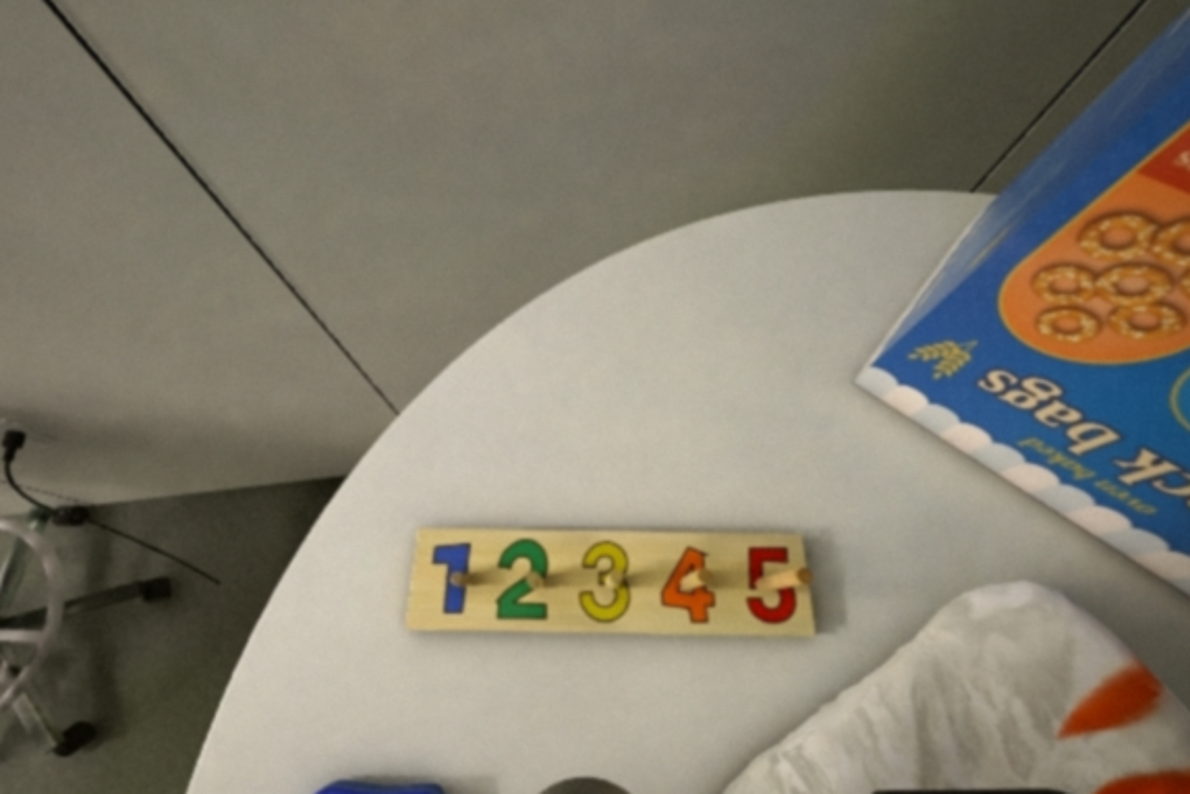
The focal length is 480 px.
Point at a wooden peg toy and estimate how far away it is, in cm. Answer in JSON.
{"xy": [484, 596], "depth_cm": 25.8}
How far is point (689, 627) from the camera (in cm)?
25.3
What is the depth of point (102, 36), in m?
0.40
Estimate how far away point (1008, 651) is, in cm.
21.5
